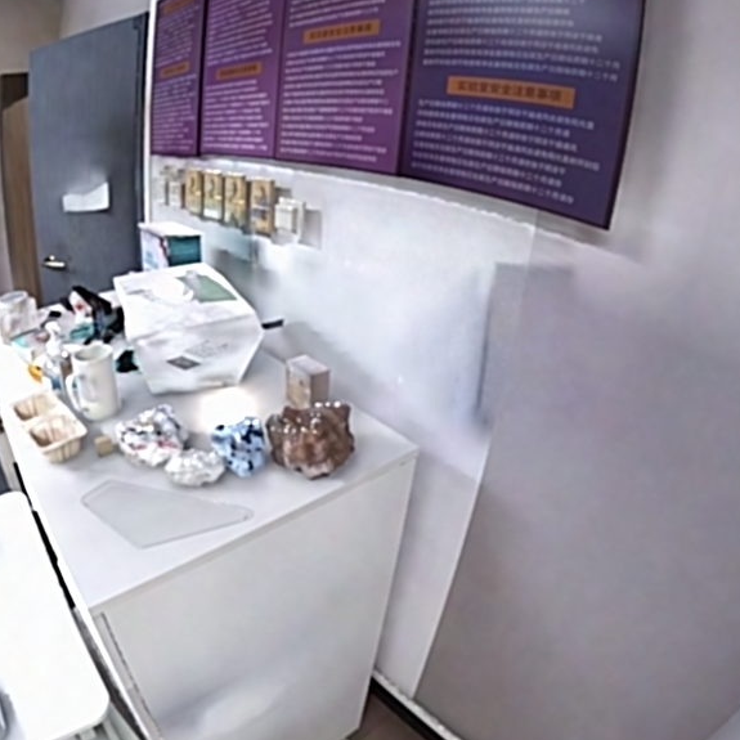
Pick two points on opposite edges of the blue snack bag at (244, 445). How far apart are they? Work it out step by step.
Actual size ≈ 8.0 cm
Edges: (212, 445), (264, 445)
Size in the image = 264 - 212 = 52 px
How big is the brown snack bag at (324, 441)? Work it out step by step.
Actual size ≈ 13.7 cm
Edges: (270, 445), (355, 439)
Size in the image = √((355 - 270)² + (445 - 439)²) = 85 px
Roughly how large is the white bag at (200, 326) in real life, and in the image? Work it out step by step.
Actual size ≈ 24.1 cm
Edges: (128, 341), (257, 316)
Size in the image = √((257 - 128)² + (341 - 316)²) = 131 px
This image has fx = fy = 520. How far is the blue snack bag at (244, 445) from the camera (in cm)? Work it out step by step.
Depth = focal length × actual size / size in the image = 520 × 8.0 / 52 = 80.0 cm
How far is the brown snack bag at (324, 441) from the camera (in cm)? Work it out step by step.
Depth = focal length × actual size / size in the image = 520 × 13.7 / 85 = 83.8 cm
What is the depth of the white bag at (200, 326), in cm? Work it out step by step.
Depth = focal length × actual size / size in the image = 520 × 24.1 / 131 = 95.7 cm
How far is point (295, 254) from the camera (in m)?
1.201
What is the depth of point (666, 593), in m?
0.751
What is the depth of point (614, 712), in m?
0.893
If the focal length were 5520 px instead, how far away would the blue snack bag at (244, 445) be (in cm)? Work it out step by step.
Depth = focal length × actual size / size in the image = 5520 × 8.0 / 52 = 849.2 cm
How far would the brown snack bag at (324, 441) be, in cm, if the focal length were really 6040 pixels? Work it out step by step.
Depth = focal length × actual size / size in the image = 6040 × 13.7 / 85 = 973.5 cm
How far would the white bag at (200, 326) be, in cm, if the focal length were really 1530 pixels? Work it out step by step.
Depth = focal length × actual size / size in the image = 1530 × 24.1 / 131 = 281.5 cm
